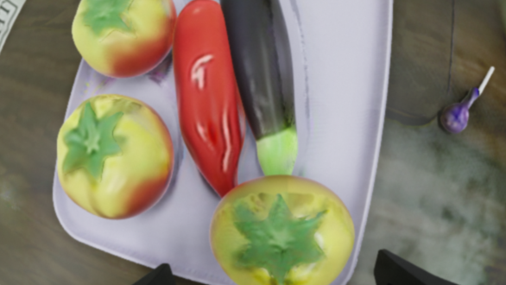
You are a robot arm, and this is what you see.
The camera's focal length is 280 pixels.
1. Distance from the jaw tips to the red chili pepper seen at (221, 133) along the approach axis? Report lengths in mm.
57 millimeters
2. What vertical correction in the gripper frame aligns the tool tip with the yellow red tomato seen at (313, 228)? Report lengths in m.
0.014 meters up
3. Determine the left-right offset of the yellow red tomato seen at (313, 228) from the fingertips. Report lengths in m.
0.018 meters right
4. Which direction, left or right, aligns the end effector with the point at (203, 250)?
Left
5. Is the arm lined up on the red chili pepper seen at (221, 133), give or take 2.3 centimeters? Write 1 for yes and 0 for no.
0
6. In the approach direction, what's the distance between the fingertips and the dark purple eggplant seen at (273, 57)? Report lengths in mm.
73 millimeters
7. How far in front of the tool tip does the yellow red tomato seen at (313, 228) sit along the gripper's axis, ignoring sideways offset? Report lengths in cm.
1.2 centimeters
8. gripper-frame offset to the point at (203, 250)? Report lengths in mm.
44 millimeters left, then 34 millimeters down, then 54 millimeters forward
